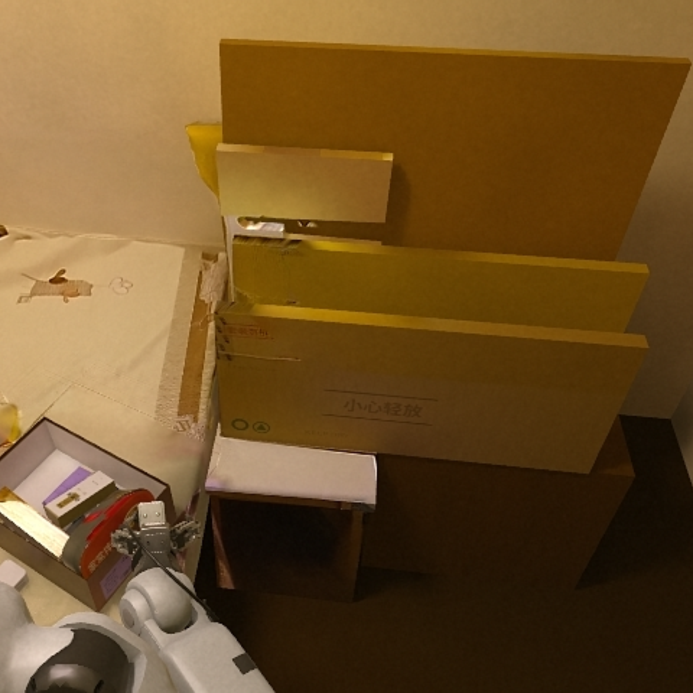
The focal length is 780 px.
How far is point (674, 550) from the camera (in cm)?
215.5
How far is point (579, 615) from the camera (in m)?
2.02
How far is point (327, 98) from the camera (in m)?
1.55
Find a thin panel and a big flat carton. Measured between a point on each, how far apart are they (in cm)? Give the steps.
Thin panel: pixel (364, 182), depth ≈ 160.8 cm
Big flat carton: pixel (306, 360), depth ≈ 161.7 cm
Offset in the image plane ≈ 38.4 cm
Depth offset = 161.7 - 160.8 = 0.9 cm
Straight-line distance = sqrt(offset in the image plane^2 + depth offset^2) = sqrt(38.4^2 + 0.9^2) = 38.4 cm
